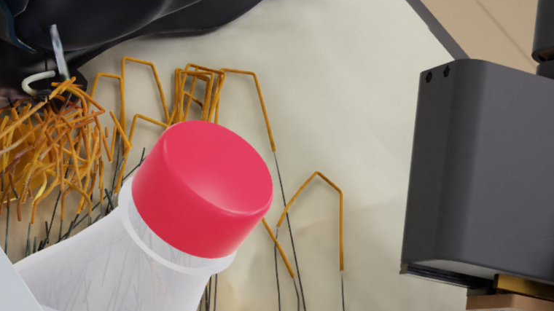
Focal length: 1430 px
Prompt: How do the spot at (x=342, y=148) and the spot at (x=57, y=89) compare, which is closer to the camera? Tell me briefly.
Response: The spot at (x=57, y=89) is nearer.

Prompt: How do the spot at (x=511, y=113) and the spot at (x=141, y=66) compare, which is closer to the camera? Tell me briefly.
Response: The spot at (x=511, y=113) is nearer.

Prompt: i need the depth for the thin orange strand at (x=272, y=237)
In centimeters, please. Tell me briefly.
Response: 68.4 centimeters.

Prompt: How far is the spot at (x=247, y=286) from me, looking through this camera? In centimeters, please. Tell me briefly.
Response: Roughly 65.5 centimeters from the viewpoint.

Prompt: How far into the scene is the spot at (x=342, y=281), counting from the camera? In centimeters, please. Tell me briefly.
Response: Somewhere near 68.9 centimeters.

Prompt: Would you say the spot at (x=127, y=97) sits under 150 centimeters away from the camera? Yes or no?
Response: Yes

